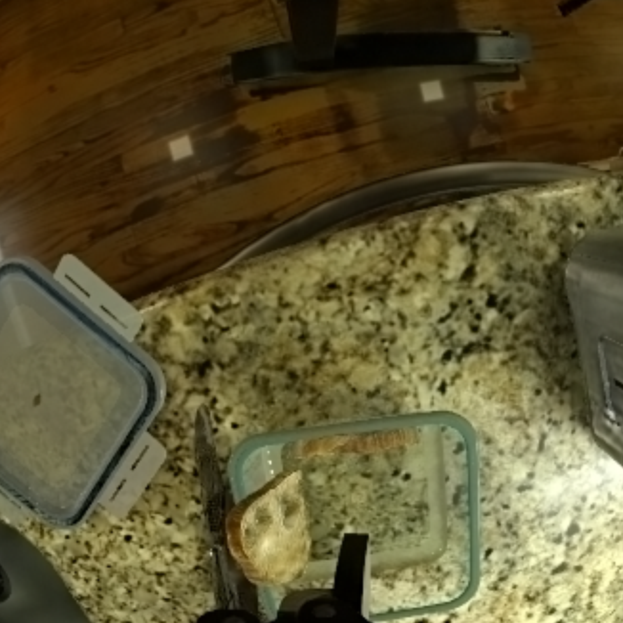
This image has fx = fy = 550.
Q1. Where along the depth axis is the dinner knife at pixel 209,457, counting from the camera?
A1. 40 centimeters

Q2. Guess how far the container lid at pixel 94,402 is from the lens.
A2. 39 centimeters

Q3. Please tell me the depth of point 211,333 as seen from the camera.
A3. 38 centimeters

